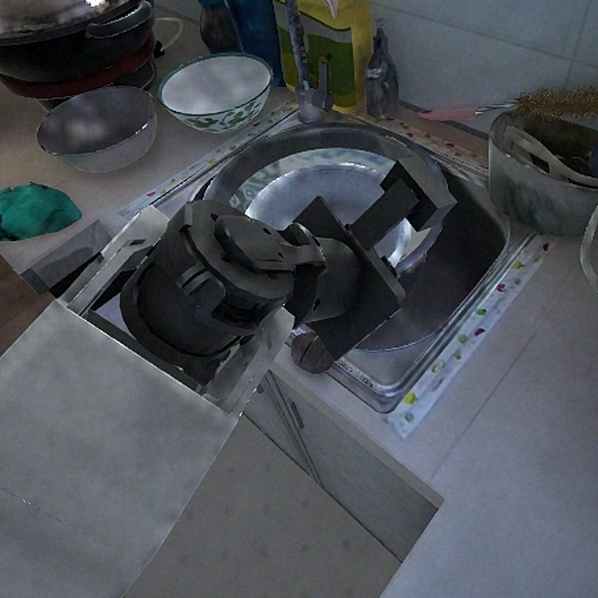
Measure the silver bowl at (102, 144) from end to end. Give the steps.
Physical size ≈ 17.9 cm
Edge pixels: (37, 129), (156, 129)
Size in the image = 156 - 37 = 119 px
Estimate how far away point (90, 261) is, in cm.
73.1
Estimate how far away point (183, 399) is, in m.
0.200
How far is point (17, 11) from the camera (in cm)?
66.4
